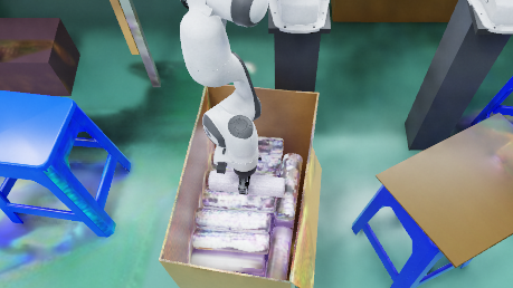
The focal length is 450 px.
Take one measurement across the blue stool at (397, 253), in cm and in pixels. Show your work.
Actual span ≈ 33.2 cm
Edge pixels: (362, 211), (423, 283)
Span in the image = sqrt((423 - 362)^2 + (283 - 211)^2) = 94 px
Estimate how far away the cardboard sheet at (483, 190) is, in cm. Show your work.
Actual span ≈ 35.9 cm
Edge pixels: (452, 136), (510, 235)
Span in the image = sqrt((510 - 452)^2 + (235 - 136)^2) = 115 px
Distance from the camera = focal length * actual span / span in the image = 450 * 35.9 / 115 = 140.5 cm
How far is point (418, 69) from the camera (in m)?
2.164
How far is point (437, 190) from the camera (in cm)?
137.0
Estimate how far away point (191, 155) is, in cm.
137.5
